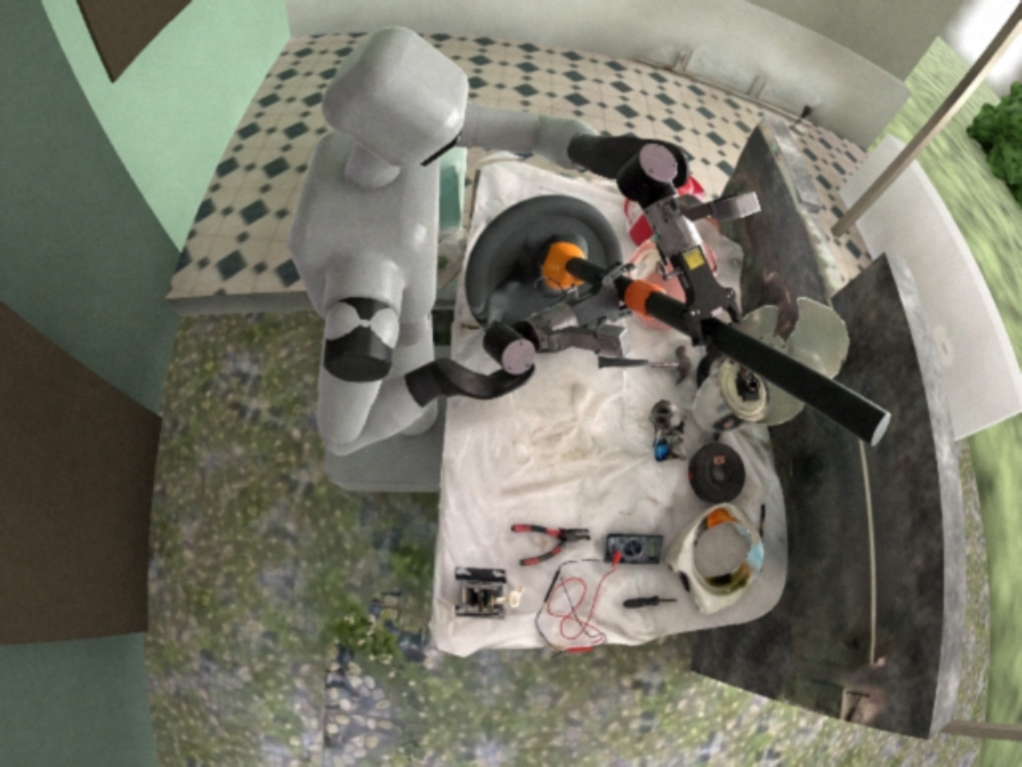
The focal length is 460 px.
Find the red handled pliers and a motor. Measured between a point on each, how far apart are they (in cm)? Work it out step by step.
Red handled pliers: at (562, 532), depth ≈ 97.2 cm
Motor: at (669, 446), depth ≈ 104.7 cm
Offset across the image ≈ 31.7 cm
Depth offset = 104.7 - 97.2 = 7.5 cm
Total distance = √(offset across the image² + depth offset²) = √(31.7² + 7.5²) = 32.6 cm
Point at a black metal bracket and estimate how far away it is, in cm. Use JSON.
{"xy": [476, 595], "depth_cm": 83.1}
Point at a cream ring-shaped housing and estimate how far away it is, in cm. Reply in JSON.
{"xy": [730, 592], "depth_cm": 92.7}
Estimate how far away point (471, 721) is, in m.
1.34
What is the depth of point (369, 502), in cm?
160.5
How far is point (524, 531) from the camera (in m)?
0.97
